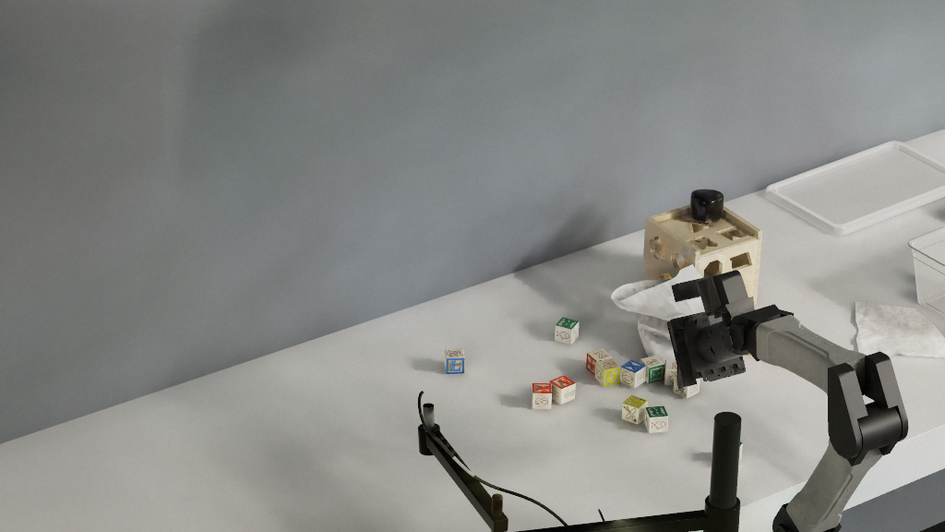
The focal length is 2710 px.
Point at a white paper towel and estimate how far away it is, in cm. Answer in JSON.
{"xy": [889, 338], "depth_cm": 449.0}
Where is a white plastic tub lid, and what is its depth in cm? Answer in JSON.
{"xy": [872, 191], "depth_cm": 493.6}
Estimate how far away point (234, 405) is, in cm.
427.5
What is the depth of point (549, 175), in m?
4.61
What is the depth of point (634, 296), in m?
4.42
